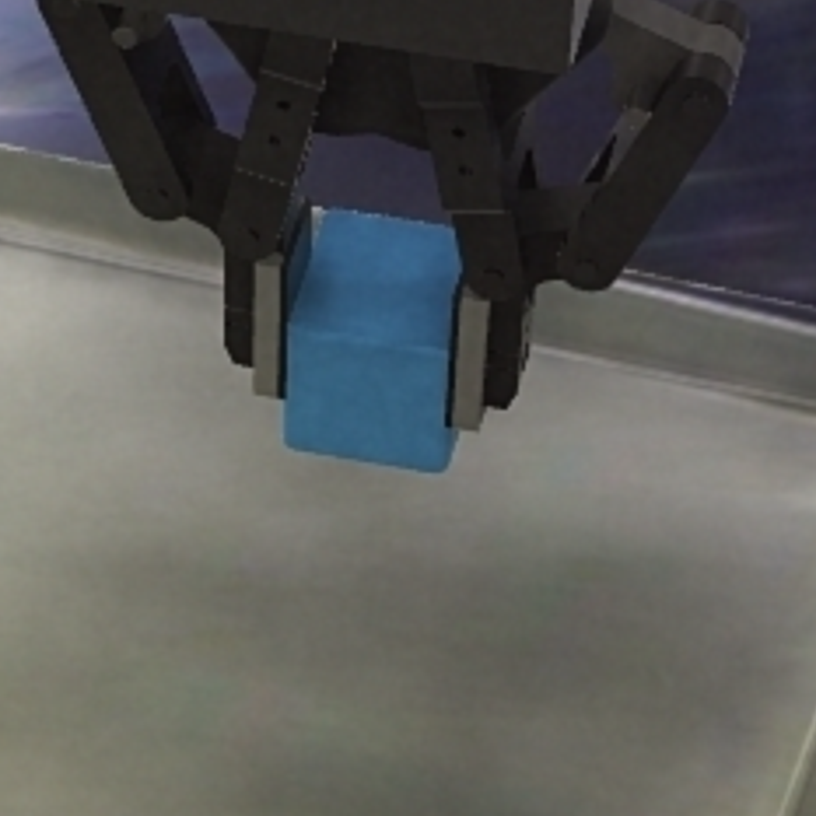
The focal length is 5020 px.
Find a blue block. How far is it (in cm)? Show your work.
Location: (365, 400)
Opposite edges: (369, 461), (380, 217)
Size in pixels = √((380 - 369)² + (461 - 217)²) = 244 px
Actual size ≈ 4.9 cm
Distance = focal length · actual size / size in pixels = 5020 · 4.9 / 244 = 100.8 cm
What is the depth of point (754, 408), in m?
1.114
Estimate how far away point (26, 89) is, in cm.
120.0
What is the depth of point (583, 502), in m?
1.091
